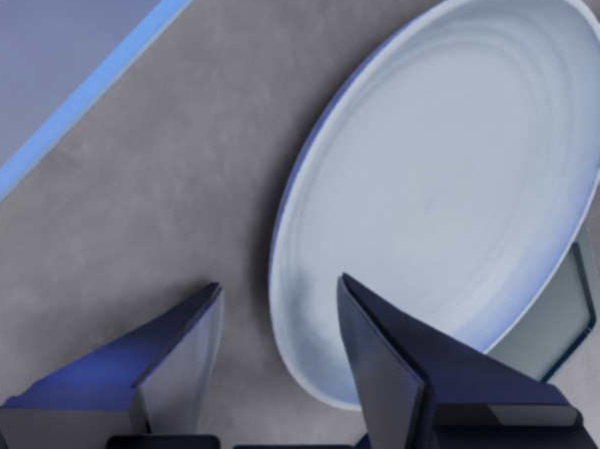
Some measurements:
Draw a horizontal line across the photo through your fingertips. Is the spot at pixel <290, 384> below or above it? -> In the photo, the spot at pixel <290, 384> is below the fingertips.
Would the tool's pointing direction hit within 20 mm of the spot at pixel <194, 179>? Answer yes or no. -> no
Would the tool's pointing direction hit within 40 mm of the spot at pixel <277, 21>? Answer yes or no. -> no
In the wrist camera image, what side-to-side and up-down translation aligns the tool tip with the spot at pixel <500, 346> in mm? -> Slide 153 mm right and 131 mm down.
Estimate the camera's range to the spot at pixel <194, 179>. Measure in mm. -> Depth: 159 mm.
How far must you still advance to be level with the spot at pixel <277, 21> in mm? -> It's 27 mm.
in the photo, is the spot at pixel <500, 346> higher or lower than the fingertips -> The spot at pixel <500, 346> is lower in the photo.
